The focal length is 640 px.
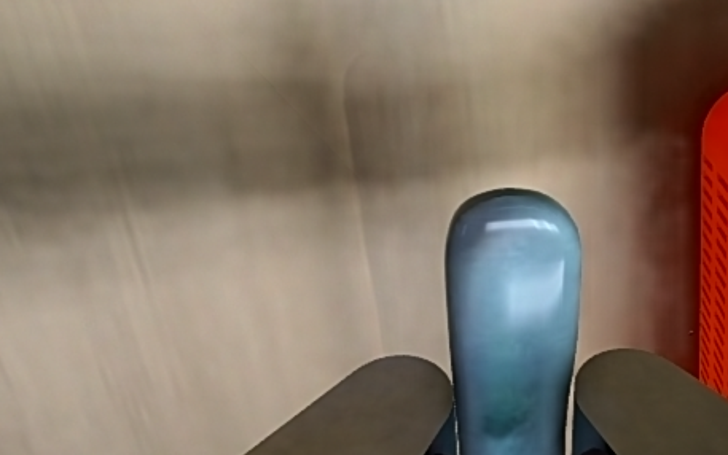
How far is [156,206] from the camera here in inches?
9.59

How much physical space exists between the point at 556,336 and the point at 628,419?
18 millimetres

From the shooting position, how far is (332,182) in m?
0.240

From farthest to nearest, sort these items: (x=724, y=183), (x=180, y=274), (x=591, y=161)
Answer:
(x=180, y=274) → (x=591, y=161) → (x=724, y=183)

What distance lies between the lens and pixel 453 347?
10.9 centimetres

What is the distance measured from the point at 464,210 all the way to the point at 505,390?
1.37 inches

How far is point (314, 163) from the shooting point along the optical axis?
0.774 feet

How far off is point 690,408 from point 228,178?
0.576 feet

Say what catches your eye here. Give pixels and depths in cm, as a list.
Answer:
- grey handled knife [505, 293]: 9.9 cm

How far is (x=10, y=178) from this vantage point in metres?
0.237

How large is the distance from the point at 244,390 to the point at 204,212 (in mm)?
84

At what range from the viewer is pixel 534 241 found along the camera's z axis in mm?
94

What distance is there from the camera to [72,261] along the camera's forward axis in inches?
10.01

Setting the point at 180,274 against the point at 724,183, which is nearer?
the point at 724,183

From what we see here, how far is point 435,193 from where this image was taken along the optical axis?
243mm

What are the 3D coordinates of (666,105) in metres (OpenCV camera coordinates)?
(0.117, -0.047, 0.226)

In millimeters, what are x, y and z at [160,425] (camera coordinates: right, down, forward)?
(-79, 78, 295)
